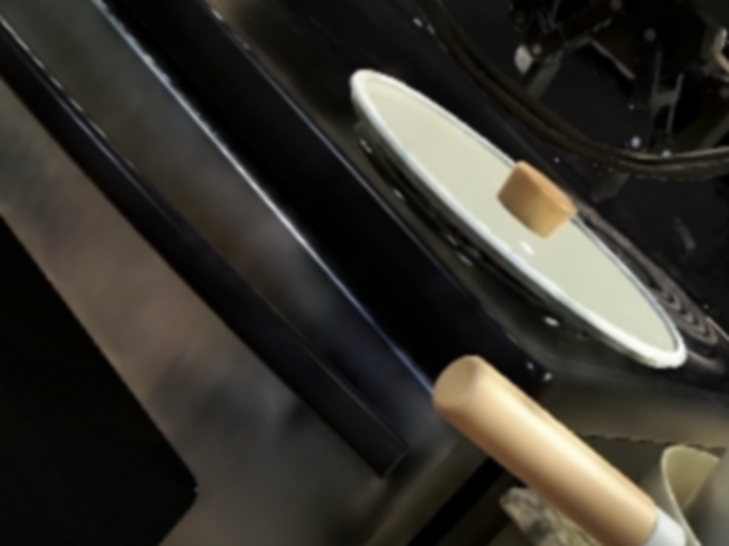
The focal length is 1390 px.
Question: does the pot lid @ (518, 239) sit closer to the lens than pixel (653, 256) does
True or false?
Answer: True

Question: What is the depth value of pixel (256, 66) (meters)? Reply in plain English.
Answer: Approximately 0.713 metres.

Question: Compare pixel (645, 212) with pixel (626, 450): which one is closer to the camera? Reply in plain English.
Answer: Pretty sure it's pixel (626, 450).

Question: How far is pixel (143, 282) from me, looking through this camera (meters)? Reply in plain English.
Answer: Estimated at 0.733 metres.

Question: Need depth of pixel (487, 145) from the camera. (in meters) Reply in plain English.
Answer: The depth is 0.900 metres.

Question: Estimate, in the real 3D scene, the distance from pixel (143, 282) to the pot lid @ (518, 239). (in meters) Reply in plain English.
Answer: That's roughly 0.198 metres.

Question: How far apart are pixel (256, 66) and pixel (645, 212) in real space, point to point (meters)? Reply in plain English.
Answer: Roughly 0.567 metres in a straight line.

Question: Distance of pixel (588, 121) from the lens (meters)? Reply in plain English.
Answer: Roughly 1.236 metres.

